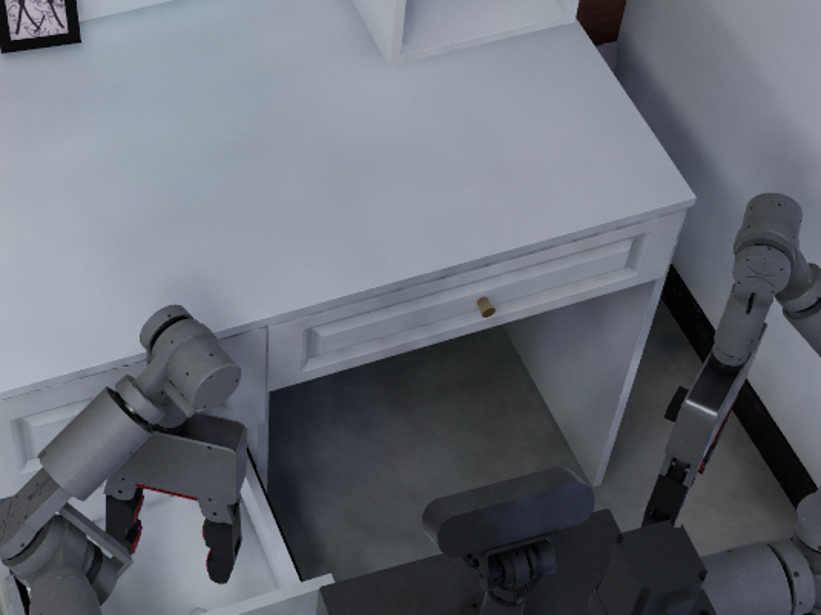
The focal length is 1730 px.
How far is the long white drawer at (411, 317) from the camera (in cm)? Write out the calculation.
Real size ≈ 59.6 cm
Endpoints: (265, 359), (675, 242)
Apparent size = √((675 − 265)² + (359 − 242)²) = 426 px
Depth = focal length × real size / apparent size = 1730 × 59.6 / 426 = 242.0 cm
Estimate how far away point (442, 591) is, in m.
1.723
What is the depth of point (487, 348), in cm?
308.5
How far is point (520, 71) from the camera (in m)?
2.435
